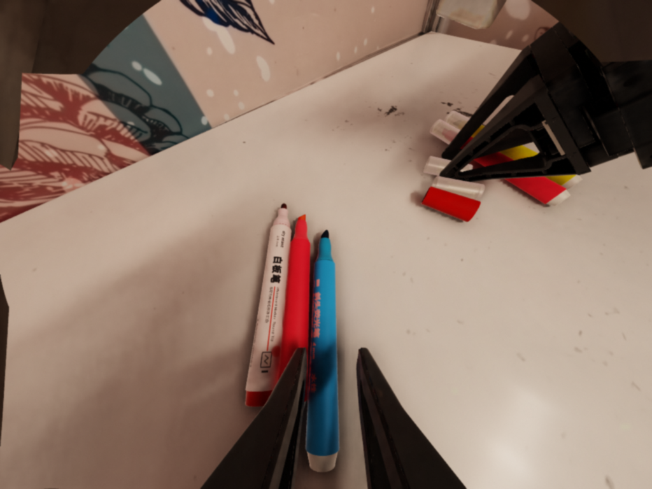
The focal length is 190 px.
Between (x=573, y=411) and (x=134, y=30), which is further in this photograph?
(x=134, y=30)

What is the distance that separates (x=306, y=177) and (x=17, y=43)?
18.9 centimetres

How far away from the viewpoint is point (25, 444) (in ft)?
0.315

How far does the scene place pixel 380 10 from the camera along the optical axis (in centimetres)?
36.0

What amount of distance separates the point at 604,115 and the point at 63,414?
31.1 cm

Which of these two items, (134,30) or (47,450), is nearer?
(47,450)

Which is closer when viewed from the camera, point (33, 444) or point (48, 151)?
point (33, 444)

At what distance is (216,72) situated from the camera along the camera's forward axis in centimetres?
24.8

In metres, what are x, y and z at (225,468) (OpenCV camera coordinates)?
(-0.023, 0.051, 0.043)

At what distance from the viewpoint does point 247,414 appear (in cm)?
9.9

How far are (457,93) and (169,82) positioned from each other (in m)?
0.375

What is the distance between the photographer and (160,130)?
241mm

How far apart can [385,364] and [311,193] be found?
0.476ft

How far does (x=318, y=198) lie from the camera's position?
0.175 m

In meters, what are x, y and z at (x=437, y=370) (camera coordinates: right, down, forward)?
(0.063, 0.071, 0.106)

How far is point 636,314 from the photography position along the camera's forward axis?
0.118m

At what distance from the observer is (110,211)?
0.572 feet
